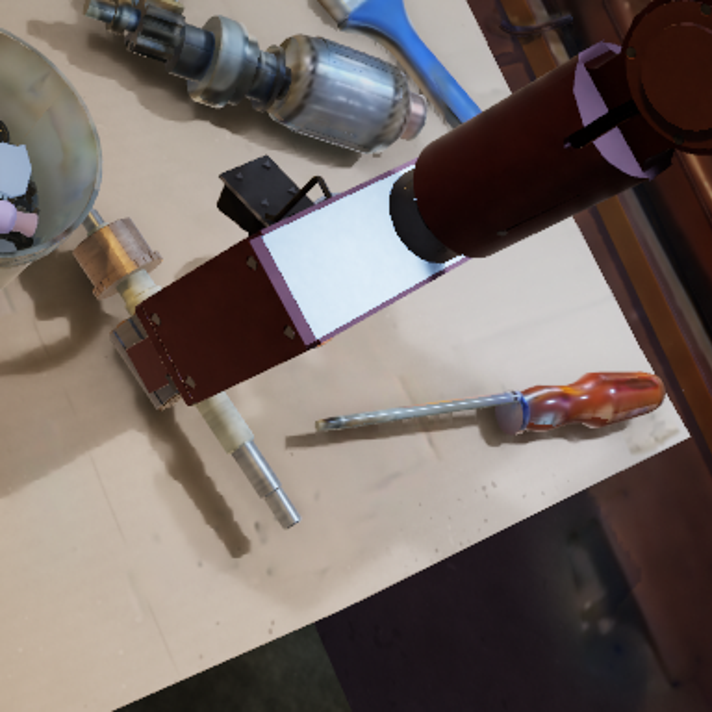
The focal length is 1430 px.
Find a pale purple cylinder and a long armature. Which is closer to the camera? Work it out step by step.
Pale purple cylinder: pixel (6, 212), depth: about 60.9 cm
Long armature: pixel (360, 97), depth: about 76.7 cm
Depths: 60.9 < 76.7
Closer to the camera: pale purple cylinder
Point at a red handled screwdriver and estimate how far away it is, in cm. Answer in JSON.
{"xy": [573, 399], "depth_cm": 80.5}
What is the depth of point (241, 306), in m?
0.50
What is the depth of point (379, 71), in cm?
77.6
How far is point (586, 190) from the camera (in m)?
0.47
